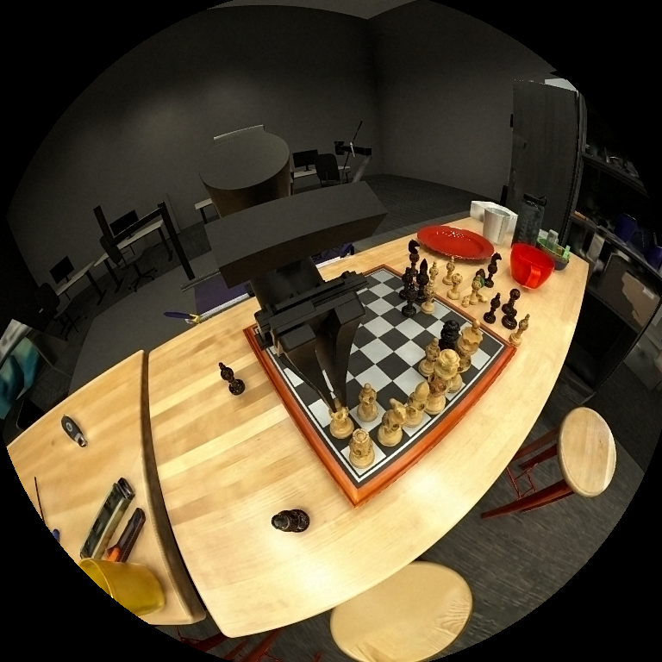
- Looking at this photo, what's the depth of the dark water bottle seen at (531, 212)?
- 49.2 cm from the camera.
- Under 10 cm from the camera, point (468, 468)?
- no
- Which has the larger distance to the camera, point (365, 343) or the light pawn seen at (367, 407)?
- That's point (365, 343).
